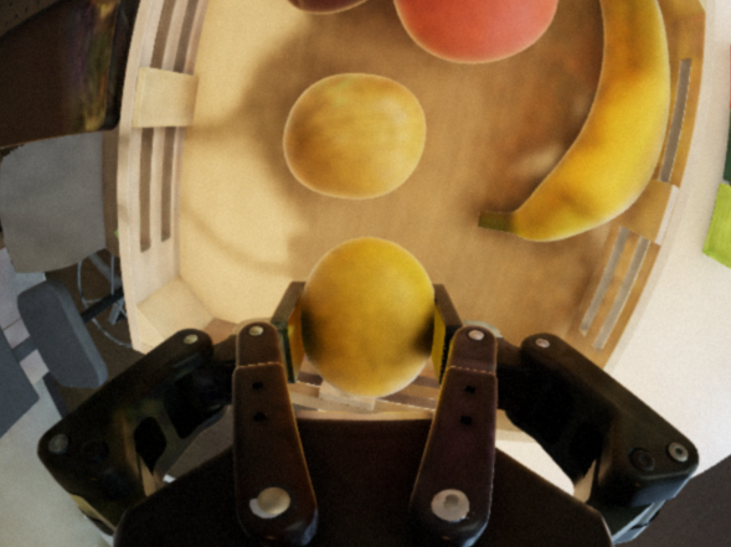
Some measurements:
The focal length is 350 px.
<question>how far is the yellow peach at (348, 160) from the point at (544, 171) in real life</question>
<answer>Approximately 11.3cm.</answer>
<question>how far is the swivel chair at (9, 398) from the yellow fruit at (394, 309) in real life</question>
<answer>Approximately 160.2cm.</answer>
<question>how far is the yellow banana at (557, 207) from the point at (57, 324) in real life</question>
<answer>Approximately 139.3cm.</answer>
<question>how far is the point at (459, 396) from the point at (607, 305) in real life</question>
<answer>Approximately 15.4cm.</answer>
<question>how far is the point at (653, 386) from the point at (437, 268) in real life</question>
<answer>Approximately 22.9cm.</answer>
